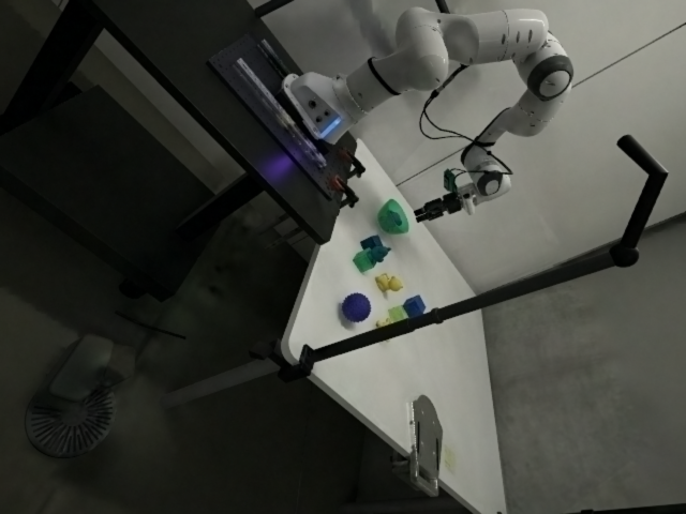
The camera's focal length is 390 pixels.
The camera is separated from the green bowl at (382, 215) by 1.54 meters.
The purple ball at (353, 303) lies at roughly 1.09 meters from the camera.
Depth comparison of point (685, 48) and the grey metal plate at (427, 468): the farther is point (685, 48).
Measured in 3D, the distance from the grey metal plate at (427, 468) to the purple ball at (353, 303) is 0.53 meters.
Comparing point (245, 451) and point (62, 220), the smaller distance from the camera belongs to point (62, 220).
